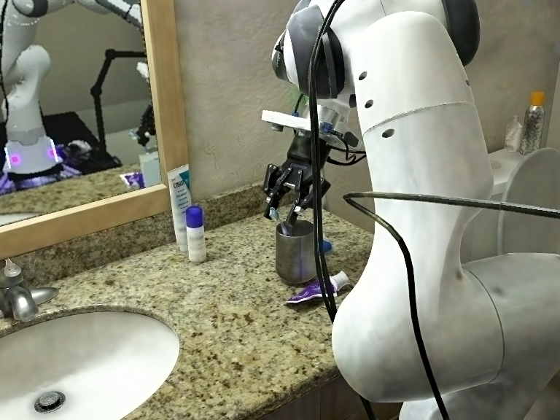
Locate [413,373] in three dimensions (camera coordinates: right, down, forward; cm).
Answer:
(10.8, 13.3, 48.3)

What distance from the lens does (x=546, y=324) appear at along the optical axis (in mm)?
511

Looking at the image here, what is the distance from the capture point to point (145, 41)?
118.1 centimetres

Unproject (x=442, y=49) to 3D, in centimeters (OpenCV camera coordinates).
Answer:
(14.7, -14.5, 53.8)

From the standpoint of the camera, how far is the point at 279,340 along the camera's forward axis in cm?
101.4

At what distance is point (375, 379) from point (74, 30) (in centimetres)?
89.8

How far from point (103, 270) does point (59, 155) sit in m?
0.260

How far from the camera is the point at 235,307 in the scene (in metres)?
1.111

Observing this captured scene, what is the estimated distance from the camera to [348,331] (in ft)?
1.647

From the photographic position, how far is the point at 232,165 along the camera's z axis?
4.618 ft

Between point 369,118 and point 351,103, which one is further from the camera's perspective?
point 351,103

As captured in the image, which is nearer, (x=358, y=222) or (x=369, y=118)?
(x=369, y=118)

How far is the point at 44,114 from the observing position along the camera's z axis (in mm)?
1115

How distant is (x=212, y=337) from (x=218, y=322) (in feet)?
0.148

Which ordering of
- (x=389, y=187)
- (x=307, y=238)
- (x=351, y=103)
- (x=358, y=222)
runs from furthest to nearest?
(x=358, y=222) → (x=307, y=238) → (x=351, y=103) → (x=389, y=187)

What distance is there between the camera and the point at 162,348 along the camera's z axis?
1.121 meters

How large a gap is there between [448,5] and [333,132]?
0.410m
